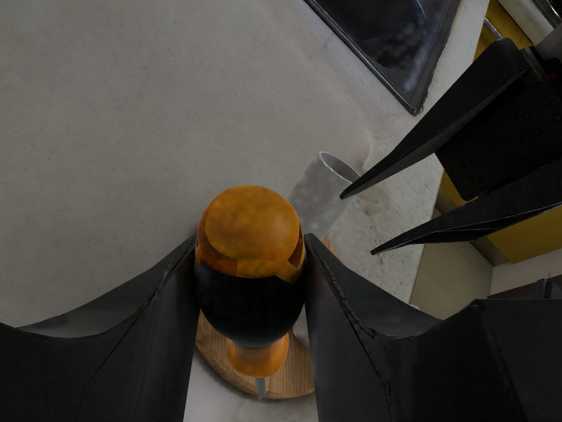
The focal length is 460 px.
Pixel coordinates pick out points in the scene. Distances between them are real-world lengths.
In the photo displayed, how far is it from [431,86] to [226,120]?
1.609 ft

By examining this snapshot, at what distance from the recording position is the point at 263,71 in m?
0.578

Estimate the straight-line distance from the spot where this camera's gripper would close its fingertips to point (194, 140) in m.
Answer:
0.341

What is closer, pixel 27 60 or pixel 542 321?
pixel 542 321

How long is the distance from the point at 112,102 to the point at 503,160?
335 millimetres

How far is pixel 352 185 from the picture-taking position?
28.7 centimetres

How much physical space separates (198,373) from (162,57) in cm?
32.2

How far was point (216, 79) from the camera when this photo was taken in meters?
0.523

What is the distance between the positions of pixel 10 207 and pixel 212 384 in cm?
20.8

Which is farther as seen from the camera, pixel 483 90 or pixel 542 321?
pixel 483 90

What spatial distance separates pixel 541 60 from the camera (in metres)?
0.242

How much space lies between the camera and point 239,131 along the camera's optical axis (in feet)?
1.676

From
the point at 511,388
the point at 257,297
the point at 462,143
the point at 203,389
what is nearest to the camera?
the point at 511,388

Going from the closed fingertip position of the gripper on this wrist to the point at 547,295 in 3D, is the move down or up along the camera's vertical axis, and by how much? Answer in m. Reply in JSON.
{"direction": "down", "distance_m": 0.125}

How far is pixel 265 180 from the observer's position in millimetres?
503

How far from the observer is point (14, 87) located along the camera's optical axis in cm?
37.9

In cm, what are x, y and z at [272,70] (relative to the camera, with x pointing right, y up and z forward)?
(-1.1, 17.9, 58.9)

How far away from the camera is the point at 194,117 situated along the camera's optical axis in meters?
0.481

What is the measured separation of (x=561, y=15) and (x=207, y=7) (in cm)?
161.0

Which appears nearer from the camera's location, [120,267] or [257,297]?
[257,297]

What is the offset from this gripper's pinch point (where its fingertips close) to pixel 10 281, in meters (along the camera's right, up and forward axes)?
(-0.180, -0.044, 0.175)

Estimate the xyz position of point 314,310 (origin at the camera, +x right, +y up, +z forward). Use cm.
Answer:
(0.9, -2.6, 12.3)

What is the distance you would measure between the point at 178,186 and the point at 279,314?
0.328m

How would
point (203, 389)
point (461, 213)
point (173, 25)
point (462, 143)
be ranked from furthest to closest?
1. point (173, 25)
2. point (203, 389)
3. point (462, 143)
4. point (461, 213)

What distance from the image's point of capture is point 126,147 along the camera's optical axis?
41.9 centimetres

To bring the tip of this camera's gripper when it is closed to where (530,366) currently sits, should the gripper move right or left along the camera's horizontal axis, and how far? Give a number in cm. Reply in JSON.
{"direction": "right", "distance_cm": 2.6}

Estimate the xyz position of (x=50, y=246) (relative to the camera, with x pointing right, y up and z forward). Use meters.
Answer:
(-0.174, -0.027, 0.345)
